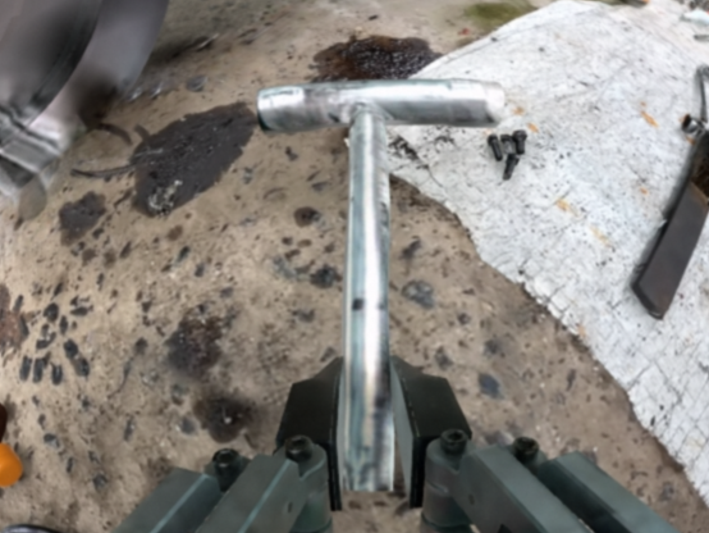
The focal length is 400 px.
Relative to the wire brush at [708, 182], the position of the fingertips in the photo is lower.
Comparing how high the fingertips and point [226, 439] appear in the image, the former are higher.
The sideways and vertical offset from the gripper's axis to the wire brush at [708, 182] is 27.8 cm right and 9.5 cm up.
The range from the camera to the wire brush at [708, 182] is 21.4 cm.
